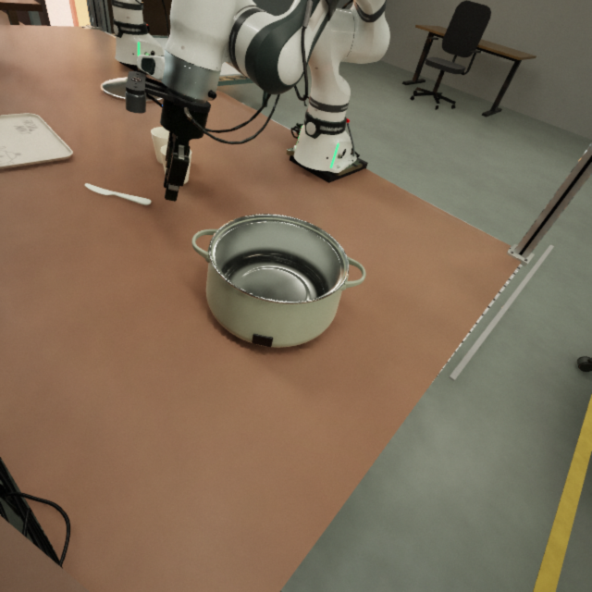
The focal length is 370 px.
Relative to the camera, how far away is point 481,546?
3.885ft

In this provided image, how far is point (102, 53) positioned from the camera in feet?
5.575

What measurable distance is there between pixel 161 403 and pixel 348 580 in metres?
0.894

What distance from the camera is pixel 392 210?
3.644 feet

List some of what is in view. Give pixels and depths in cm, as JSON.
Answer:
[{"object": "light green pot", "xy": [266, 302], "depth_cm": 56.7}, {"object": "white tray", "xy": [30, 134], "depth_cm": 104.1}]

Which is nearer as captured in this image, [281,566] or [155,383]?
[281,566]

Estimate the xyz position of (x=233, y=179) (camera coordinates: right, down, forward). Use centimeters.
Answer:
(-18.0, -33.4, 107.2)

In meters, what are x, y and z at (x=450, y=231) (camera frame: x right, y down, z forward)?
(0.447, -0.187, 1.080)

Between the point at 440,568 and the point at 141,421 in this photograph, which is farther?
the point at 440,568

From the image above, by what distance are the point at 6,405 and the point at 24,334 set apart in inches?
5.08

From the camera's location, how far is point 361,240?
0.964 metres

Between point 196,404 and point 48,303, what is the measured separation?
1.074ft

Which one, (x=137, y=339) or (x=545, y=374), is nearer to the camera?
(x=137, y=339)

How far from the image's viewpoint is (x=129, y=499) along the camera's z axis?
45.5 cm

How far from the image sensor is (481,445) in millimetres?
1444

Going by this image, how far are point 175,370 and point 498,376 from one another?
1608 mm

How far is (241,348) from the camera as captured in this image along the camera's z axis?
649mm

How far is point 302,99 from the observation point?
600 millimetres
